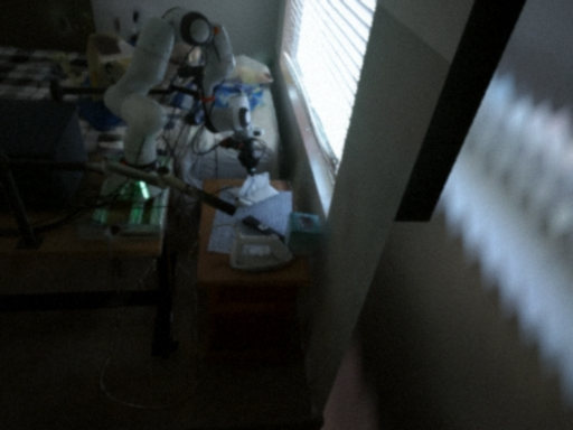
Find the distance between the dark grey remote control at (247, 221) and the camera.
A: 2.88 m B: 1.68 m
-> B
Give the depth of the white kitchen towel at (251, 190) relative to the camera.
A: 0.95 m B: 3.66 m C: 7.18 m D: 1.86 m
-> D
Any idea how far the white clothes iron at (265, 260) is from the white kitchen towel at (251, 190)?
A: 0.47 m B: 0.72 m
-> A
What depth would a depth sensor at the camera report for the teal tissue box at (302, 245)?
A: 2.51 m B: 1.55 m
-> B
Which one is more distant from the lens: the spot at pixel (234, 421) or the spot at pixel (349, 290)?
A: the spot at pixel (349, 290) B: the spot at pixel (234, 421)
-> B
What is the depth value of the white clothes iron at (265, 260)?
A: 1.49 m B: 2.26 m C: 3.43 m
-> A
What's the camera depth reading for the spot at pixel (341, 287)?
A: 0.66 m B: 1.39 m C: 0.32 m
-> B
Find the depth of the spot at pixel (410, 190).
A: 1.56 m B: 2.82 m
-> A
